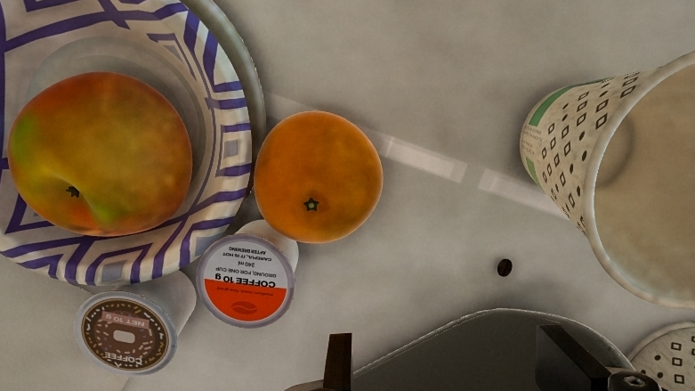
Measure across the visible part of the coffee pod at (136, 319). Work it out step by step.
Actual size ≈ 4.8 cm
Opposite edges: (127, 284), (150, 373)
Apparent size = √((150 - 127)² + (373 - 284)²) = 92 px
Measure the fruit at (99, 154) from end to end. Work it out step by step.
Actual size ≈ 7.5 cm
Opposite edges: (99, 71), (99, 235)
Apparent size = 235 - 71 = 164 px
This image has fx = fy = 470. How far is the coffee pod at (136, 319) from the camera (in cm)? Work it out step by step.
Distance = focal length × actual size / apparent size = 470 × 4.8 / 92 = 24.5 cm
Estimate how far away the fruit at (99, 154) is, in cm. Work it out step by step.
Distance = focal length × actual size / apparent size = 470 × 7.5 / 164 = 21.5 cm
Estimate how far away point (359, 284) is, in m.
0.28
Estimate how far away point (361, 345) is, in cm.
29.3
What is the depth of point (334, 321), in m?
0.29
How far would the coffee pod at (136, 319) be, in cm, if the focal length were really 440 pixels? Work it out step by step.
Distance = focal length × actual size / apparent size = 440 × 4.8 / 92 = 23.0 cm
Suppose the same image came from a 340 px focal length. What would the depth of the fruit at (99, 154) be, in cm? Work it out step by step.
Distance = focal length × actual size / apparent size = 340 × 7.5 / 164 = 15.5 cm
